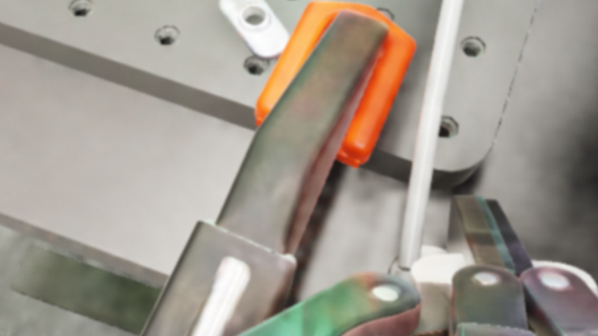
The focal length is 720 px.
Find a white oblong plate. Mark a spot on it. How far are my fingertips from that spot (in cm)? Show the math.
Where the fingertips would meet: at (469, 234), depth: about 17.2 cm
White oblong plate: at (262, 40), depth: about 18.6 cm
Forward = object depth - fingertip depth = 18.6 - 17.2 = 1.4 cm
Right of the fingertips: about -5.1 cm
Down from the fingertips: about -4.9 cm
Straight-line distance = sqrt(forward^2 + right^2 + down^2) = sqrt(1.4^2 + (-5.1)^2 + (-4.9)^2) = 7.2 cm
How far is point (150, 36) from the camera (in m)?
0.190
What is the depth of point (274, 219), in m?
0.136
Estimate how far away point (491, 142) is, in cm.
17.9
